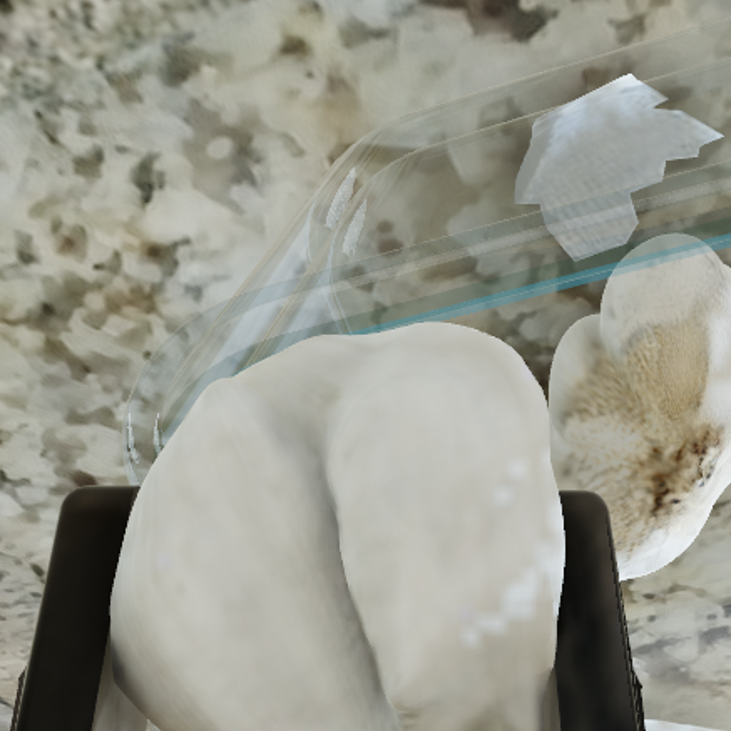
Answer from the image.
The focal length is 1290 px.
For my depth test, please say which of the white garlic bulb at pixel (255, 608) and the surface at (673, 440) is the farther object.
The surface at (673, 440)

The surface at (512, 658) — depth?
4.2 in

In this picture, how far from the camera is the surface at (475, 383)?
4.4 in

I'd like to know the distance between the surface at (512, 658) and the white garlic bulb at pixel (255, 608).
0.9 in

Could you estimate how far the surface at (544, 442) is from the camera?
4.3 in

